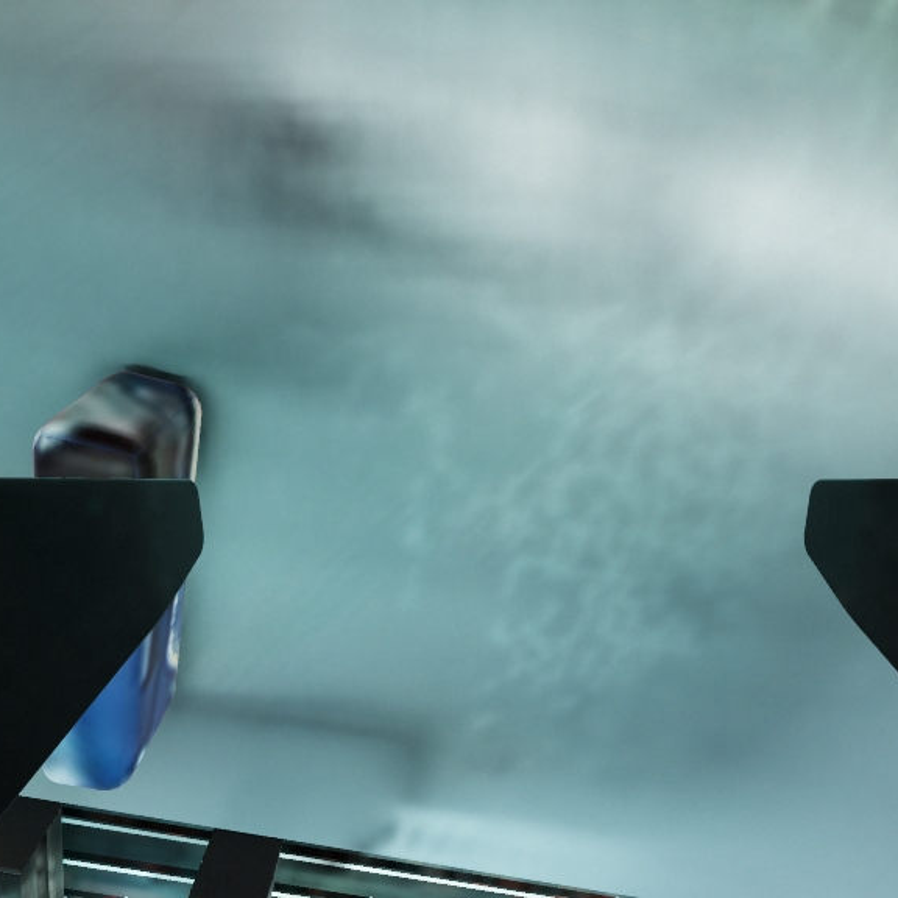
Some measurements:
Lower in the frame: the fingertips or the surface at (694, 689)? the surface at (694, 689)
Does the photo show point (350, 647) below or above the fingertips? below
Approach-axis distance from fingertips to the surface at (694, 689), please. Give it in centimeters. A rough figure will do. 13 centimeters
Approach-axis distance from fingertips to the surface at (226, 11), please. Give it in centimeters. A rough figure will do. 9 centimeters
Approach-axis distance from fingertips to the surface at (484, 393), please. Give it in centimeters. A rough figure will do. 11 centimeters
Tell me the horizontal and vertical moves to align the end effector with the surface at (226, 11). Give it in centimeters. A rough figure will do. left: 6 centimeters and up: 9 centimeters
